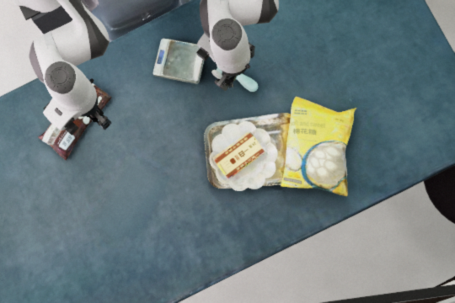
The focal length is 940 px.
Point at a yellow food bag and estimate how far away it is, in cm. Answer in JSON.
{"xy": [308, 167], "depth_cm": 236.8}
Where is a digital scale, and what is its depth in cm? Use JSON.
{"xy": [178, 61], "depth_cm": 251.0}
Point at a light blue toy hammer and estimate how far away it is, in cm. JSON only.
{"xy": [250, 85], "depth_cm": 246.1}
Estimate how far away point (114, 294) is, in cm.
242.3
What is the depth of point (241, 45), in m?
2.13
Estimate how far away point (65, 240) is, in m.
2.47
